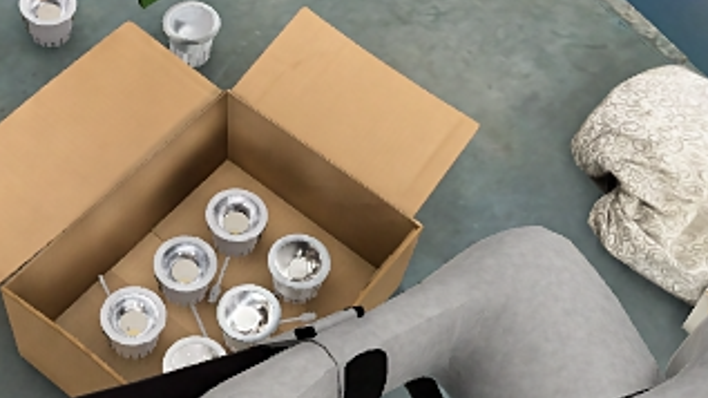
The photo places the white led fixture at (130, 314) at a depth of 131 centimetres.
In this image, the depth of the patterned cloth at (655, 206) is roughly 145 centimetres.
The camera depth at the small white light fixture at (197, 27) is 152 centimetres.
The spot at (182, 352) sits 128 centimetres from the camera.
Measured in 3D, the distance from the patterned cloth at (655, 206) to the small white light fixture at (197, 27) is 57 centimetres.
Of the spot at (601, 186) and the spot at (59, 220), the camera is farther from the spot at (601, 186).
Straight-line distance, the white led fixture at (130, 314) to the spot at (59, 220): 13 centimetres.
